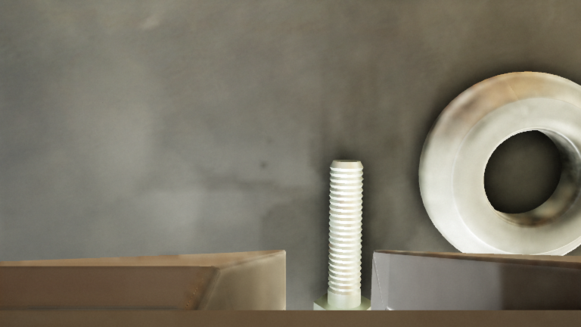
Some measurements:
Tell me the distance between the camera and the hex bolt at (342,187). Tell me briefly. Looks like 123 mm.
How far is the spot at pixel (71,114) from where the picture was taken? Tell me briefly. Around 130 mm.
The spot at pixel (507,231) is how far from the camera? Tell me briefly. 122 mm from the camera.
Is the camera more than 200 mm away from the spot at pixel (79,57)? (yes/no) No
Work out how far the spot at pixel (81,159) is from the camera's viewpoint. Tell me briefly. That's 132 mm.
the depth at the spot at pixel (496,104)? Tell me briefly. The depth is 118 mm.
